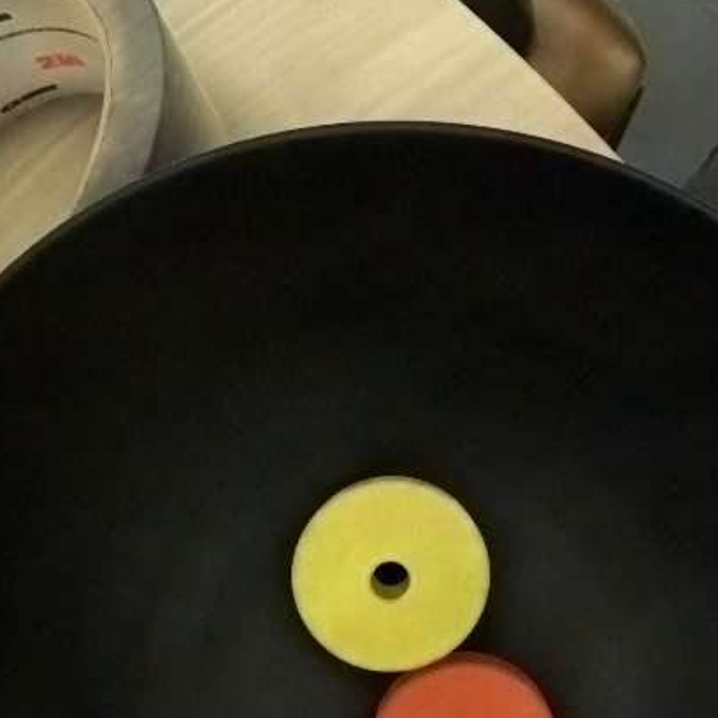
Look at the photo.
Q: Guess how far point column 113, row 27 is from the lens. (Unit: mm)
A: Approx. 106 millimeters
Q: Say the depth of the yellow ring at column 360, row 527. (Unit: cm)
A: Approx. 12.2 centimeters
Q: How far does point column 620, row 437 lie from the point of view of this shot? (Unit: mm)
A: Approx. 123 millimeters
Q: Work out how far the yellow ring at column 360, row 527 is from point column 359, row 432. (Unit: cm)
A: Approx. 2.1 centimeters
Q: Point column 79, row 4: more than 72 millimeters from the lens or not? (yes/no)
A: Yes
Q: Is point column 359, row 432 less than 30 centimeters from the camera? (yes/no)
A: Yes
